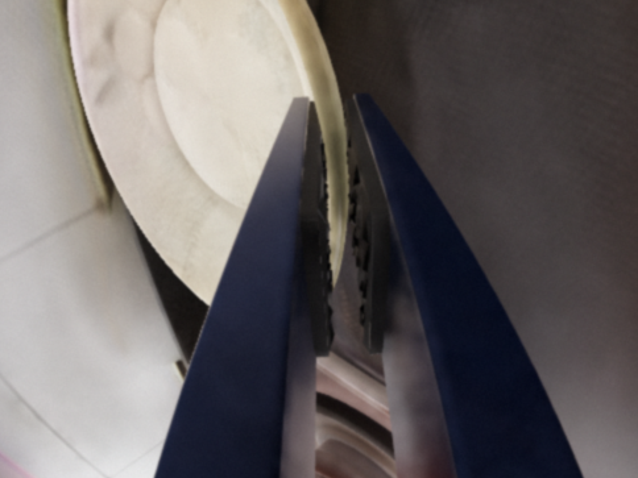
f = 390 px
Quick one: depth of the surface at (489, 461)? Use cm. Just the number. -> 1.8
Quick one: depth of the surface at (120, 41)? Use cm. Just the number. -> 15.1
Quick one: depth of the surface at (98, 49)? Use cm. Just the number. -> 15.3
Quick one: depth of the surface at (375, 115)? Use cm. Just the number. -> 6.9
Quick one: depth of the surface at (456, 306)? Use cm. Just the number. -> 2.9
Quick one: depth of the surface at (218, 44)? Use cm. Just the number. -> 11.9
